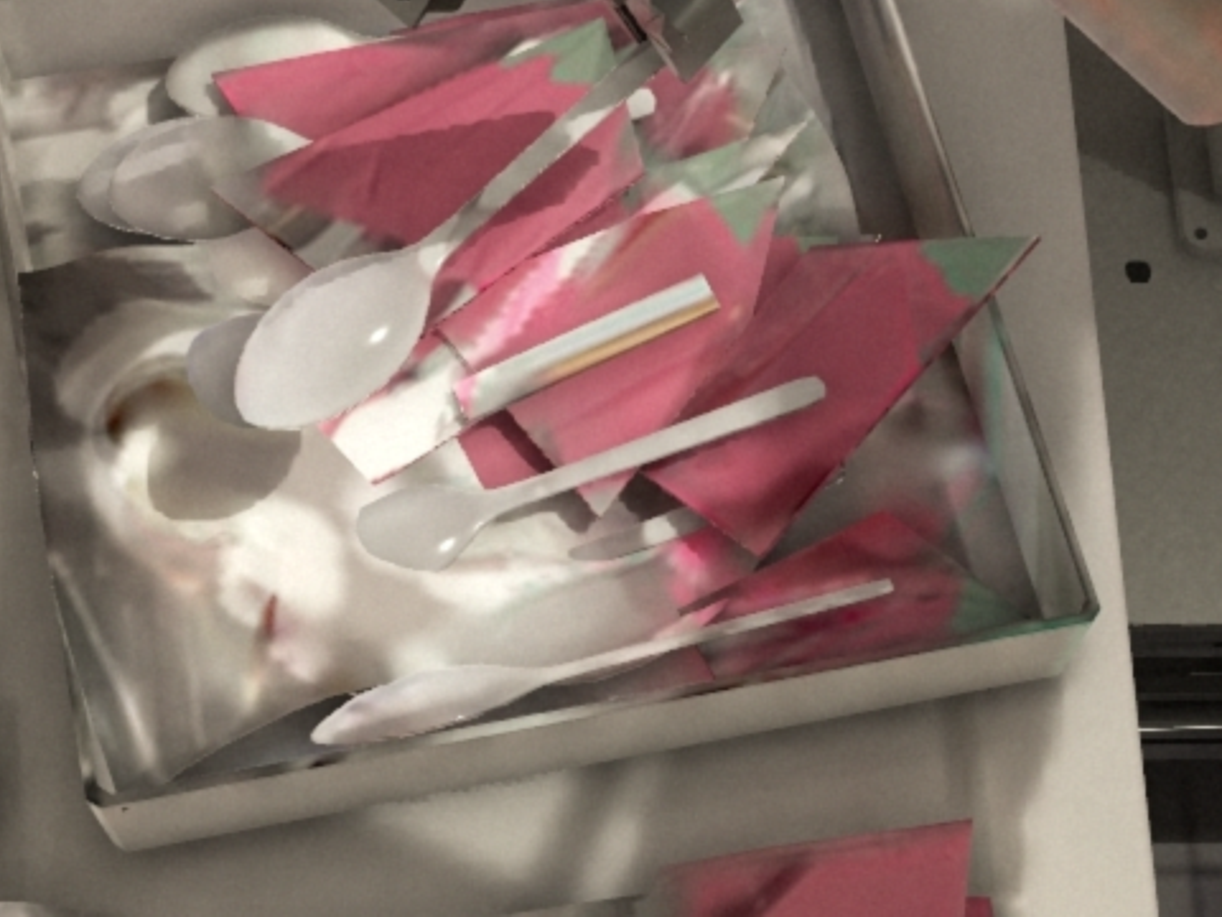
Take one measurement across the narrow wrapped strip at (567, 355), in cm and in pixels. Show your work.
Actual size: about 7.4 cm
Edges: (459, 404), (712, 290)
Apparent size = sqrt((712 - 459)^2 + (404 - 290)^2) = 277 px
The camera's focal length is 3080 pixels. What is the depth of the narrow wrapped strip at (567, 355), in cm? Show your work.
Distance from the camera = focal length * actual size / apparent size = 3080 * 7.4 / 277 = 82.3 cm
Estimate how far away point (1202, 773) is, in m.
1.702
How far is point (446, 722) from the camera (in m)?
0.743
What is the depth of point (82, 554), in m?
0.764
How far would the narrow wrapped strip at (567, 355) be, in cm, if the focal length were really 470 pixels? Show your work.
Distance from the camera = focal length * actual size / apparent size = 470 * 7.4 / 277 = 12.6 cm
